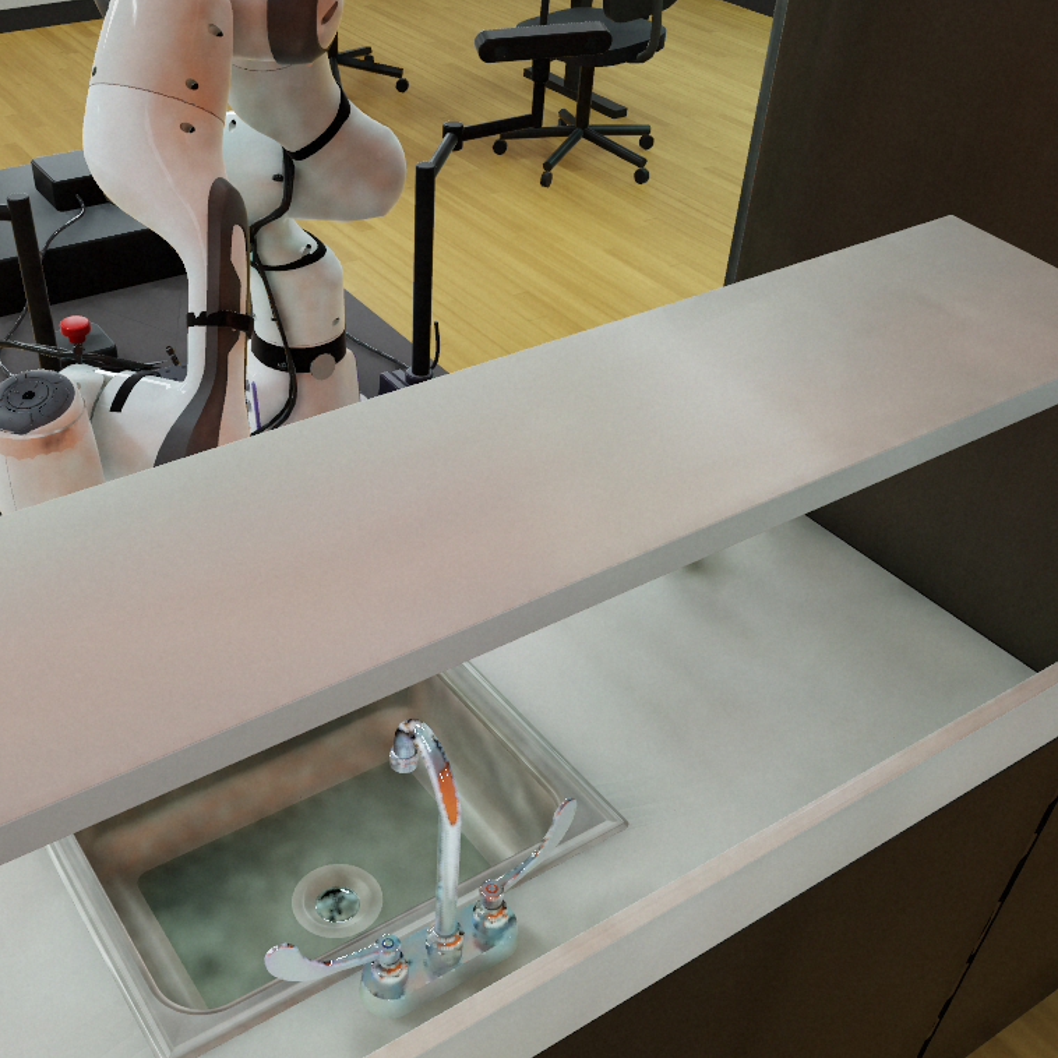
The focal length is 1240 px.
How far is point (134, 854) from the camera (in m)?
1.282
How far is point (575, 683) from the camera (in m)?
1.333
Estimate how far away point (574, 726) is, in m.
1.284
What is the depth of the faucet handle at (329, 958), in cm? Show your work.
Actual size ≈ 11.2 cm
Edge pixels: (265, 964), (400, 952)
Size in pixels = √((400 - 265)² + (964 - 952)²) = 136 px
Distance from the camera = focal length · actual size / size in pixels = 1240 · 11.2 / 136 = 102.1 cm
